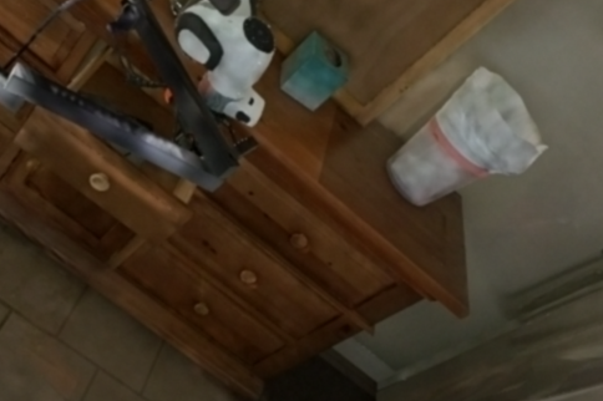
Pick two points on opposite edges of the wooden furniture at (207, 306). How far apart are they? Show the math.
True span ≈ 52.8 cm
Edge pixels: (134, 251), (270, 353)
Span in the image = √((270 - 134)² + (353 - 251)²) = 170 px
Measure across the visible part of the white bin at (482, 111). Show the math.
True span ≈ 38.1 cm
Edge pixels: (416, 204), (521, 99)
Span in the image = √((521 - 416)² + (204 - 99)²) = 148 px
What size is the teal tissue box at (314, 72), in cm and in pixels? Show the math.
True span ≈ 17.6 cm
Edge pixels: (290, 97), (338, 48)
Span in the image = √((338 - 290)² + (97 - 48)²) = 69 px
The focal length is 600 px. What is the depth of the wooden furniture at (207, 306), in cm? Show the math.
Distance = focal length × true span / span in the image = 600 × 52.8 / 170 = 186.4 cm
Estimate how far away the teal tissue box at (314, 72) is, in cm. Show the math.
Distance = focal length × true span / span in the image = 600 × 17.6 / 69 = 153.0 cm
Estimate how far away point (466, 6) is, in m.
1.462
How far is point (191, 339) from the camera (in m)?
1.908
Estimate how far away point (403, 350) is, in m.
2.371
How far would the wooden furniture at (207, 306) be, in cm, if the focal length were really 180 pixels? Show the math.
Distance = focal length × true span / span in the image = 180 × 52.8 / 170 = 55.9 cm
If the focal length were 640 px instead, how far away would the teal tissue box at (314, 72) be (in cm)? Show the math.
Distance = focal length × true span / span in the image = 640 × 17.6 / 69 = 163.2 cm
